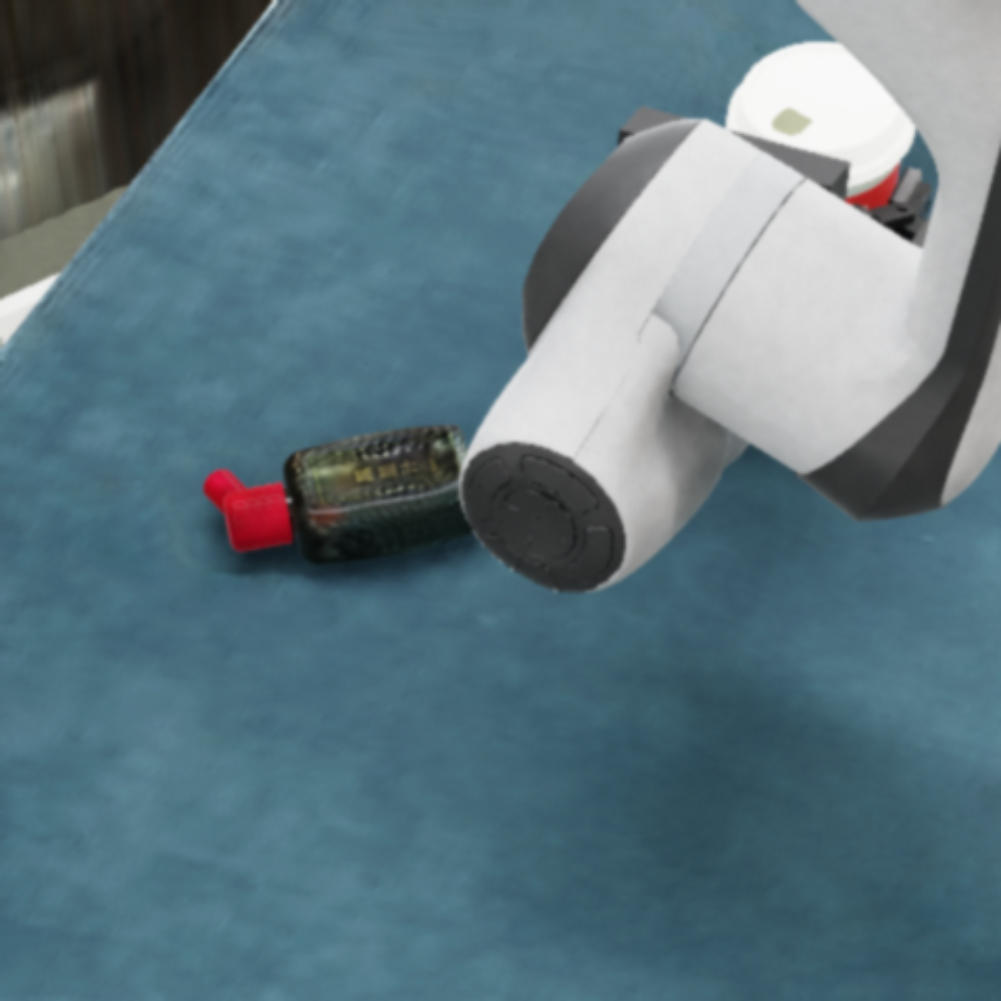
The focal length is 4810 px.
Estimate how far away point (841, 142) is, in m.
2.007
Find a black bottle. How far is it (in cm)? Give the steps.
Position in the image: (420, 470)
Edge pixels: (368, 434), (391, 556)
Span in the image = sqrt((391 - 368)^2 + (556 - 434)^2) = 124 px
Real span ≈ 5.4 cm
Depth = focal length * real span / span in the image = 4810 * 5.4 / 124 = 209.5 cm
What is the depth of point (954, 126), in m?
1.658
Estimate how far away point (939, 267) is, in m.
1.715
